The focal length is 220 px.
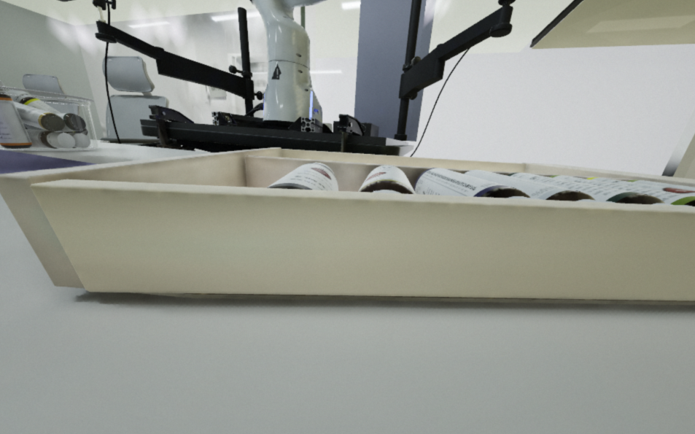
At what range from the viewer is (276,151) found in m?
0.193

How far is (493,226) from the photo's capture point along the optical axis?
0.151ft

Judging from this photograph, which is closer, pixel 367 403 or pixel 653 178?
pixel 367 403

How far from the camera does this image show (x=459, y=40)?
454 mm

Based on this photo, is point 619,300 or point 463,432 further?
point 619,300

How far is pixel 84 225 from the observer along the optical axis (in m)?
0.044

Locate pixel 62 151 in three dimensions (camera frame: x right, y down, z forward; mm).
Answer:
(-390, -90, 316)

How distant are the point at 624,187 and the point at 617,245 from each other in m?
0.076

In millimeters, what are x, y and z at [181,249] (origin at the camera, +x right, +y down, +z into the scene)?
(-34, 6, 47)

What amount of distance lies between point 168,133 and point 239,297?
715 millimetres

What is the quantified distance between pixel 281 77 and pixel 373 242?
2.116 feet

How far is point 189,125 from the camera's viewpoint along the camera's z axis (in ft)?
1.813

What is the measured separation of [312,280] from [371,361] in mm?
20

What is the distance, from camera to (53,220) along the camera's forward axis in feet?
0.143

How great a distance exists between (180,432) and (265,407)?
1.0 centimetres

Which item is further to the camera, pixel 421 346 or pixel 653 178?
pixel 653 178

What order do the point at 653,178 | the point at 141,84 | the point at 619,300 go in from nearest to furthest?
the point at 619,300 → the point at 653,178 → the point at 141,84

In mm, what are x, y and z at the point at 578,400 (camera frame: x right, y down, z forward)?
(38, 30, 36)

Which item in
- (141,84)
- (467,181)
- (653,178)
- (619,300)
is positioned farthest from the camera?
(141,84)

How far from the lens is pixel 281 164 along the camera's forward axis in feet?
0.417

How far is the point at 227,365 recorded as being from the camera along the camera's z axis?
0.039m

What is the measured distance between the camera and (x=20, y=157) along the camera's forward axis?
223 mm
